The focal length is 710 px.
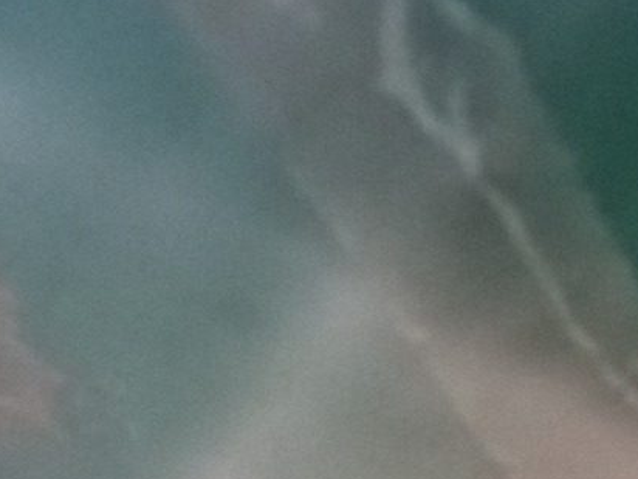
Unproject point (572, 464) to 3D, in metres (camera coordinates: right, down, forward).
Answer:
(0.052, 0.046, 0.144)

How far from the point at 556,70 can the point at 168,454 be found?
0.337 ft

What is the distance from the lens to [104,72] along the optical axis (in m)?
0.115

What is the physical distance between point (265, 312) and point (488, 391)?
0.046 m

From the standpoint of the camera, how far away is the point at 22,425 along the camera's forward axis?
0.461 ft

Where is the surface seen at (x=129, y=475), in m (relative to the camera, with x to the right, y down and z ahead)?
(-0.038, 0.048, 0.145)

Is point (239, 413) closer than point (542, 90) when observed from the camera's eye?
No

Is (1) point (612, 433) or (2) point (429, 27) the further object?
(1) point (612, 433)

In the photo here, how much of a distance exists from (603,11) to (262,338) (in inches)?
3.19

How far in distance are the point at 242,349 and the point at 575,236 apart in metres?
0.064

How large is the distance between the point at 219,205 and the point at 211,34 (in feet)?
0.093

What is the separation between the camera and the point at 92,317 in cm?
13.2

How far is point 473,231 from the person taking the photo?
0.125 m

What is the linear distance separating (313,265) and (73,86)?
50 mm

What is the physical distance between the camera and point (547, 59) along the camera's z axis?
0.375ft

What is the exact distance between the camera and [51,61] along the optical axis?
11.5cm

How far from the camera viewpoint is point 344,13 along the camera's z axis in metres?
0.112

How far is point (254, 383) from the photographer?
0.449 ft

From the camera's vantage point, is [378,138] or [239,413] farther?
[239,413]

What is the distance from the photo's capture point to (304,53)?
0.114 meters

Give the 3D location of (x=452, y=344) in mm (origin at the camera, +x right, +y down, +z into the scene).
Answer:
(25, 20, 134)
